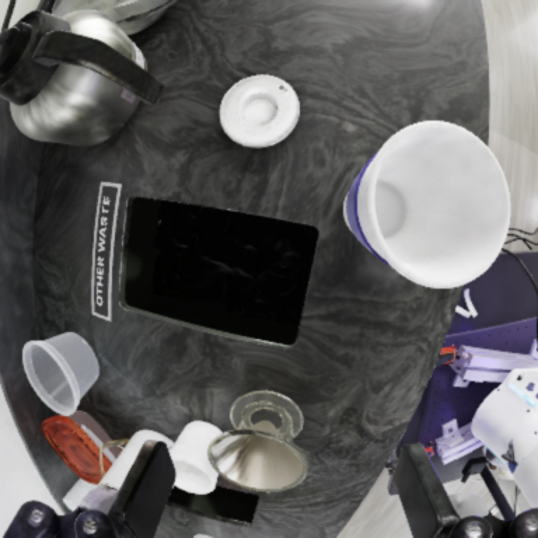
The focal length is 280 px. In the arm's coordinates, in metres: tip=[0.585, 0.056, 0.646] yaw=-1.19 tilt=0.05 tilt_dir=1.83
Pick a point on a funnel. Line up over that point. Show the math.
Funnel: pixel (268, 456)
Where the gripper would land: (301, 255)
Offset right in the image ~ -0.033 m
Offset up in the image ~ -0.193 m
Image right, in the arm's axes = (cos(yaw), sin(yaw)) = (cos(-1.19), sin(-1.19)) = (0.372, -0.928)
Image up, in the arm's axes = (-sin(yaw), cos(yaw)) = (0.928, 0.372)
Move = offset right * image right + offset up * image up = -0.033 * (0.372, -0.928) + (-0.193) * (0.928, 0.372) = (-0.191, -0.041) m
Target = tip + move = (0.585, 0.056) + (-0.191, -0.041) = (0.394, 0.015) m
Distance to move = sqrt((-0.191)**2 + (-0.041)**2) = 0.195 m
Lined up before moving (within 0.02 m)? 0.195 >= 0.02, so no
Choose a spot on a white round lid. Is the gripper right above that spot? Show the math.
White round lid: pixel (248, 122)
Where the gripper would land: (301, 255)
Offset right in the image ~ -0.050 m
Offset up in the image ~ 0.186 m
Image right, in the arm's axes = (cos(yaw), sin(yaw)) = (cos(-1.19), sin(-1.19)) = (0.372, -0.928)
Image up, in the arm's axes = (-sin(yaw), cos(yaw)) = (0.928, 0.372)
Move = offset right * image right + offset up * image up = -0.050 * (0.372, -0.928) + 0.186 * (0.928, 0.372) = (0.154, 0.116) m
Target = tip + move = (0.585, 0.056) + (0.154, 0.116) = (0.739, 0.172) m
Distance to move = sqrt(0.154**2 + 0.116**2) = 0.193 m
Lined up (within 0.02 m)? 0.193 >= 0.02, so no
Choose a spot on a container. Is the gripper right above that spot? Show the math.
Container: pixel (80, 421)
Where the gripper would land: (301, 255)
Offset right in the image ~ -0.352 m
Offset up in the image ~ -0.219 m
Image right, in the arm's axes = (cos(yaw), sin(yaw)) = (cos(-1.19), sin(-1.19)) = (0.372, -0.928)
Image up, in the arm's axes = (-sin(yaw), cos(yaw)) = (0.928, 0.372)
Move = offset right * image right + offset up * image up = -0.352 * (0.372, -0.928) + (-0.219) * (0.928, 0.372) = (-0.334, 0.245) m
Target = tip + move = (0.585, 0.056) + (-0.334, 0.245) = (0.251, 0.301) m
Distance to move = sqrt((-0.334)**2 + 0.245**2) = 0.414 m
Lined up (within 0.02 m)? 0.414 >= 0.02, so no
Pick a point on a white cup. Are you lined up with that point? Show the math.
White cup: pixel (409, 209)
Where the gripper would land: (301, 255)
Offset right in the image ~ 0.110 m
Offset up in the image ~ 0.098 m
Image right, in the arm's axes = (cos(yaw), sin(yaw)) = (cos(-1.19), sin(-1.19)) = (0.372, -0.928)
Image up, in the arm's axes = (-sin(yaw), cos(yaw)) = (0.928, 0.372)
Move = offset right * image right + offset up * image up = 0.110 * (0.372, -0.928) + 0.098 * (0.928, 0.372) = (0.132, -0.066) m
Target = tip + move = (0.585, 0.056) + (0.132, -0.066) = (0.717, -0.010) m
Distance to move = sqrt(0.132**2 + (-0.066)**2) = 0.148 m
Lined up (within 0.02 m)? 0.148 >= 0.02, so no
